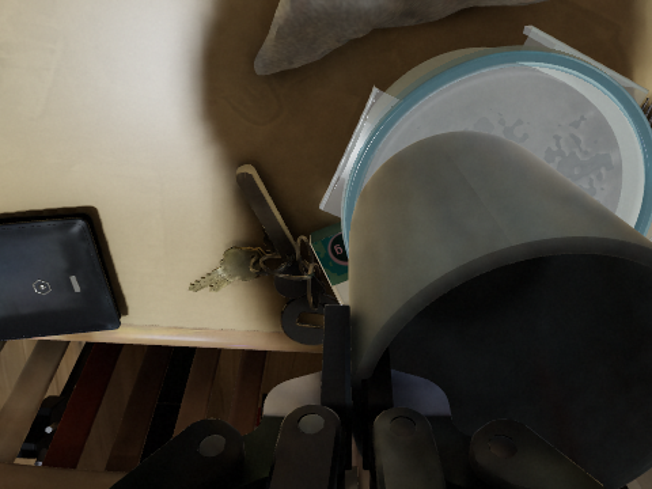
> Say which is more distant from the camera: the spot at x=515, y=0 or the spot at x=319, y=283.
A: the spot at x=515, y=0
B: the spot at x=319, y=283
B
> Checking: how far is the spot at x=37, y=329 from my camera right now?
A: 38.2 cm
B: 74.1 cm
A
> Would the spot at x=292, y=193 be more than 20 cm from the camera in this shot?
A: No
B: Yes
B
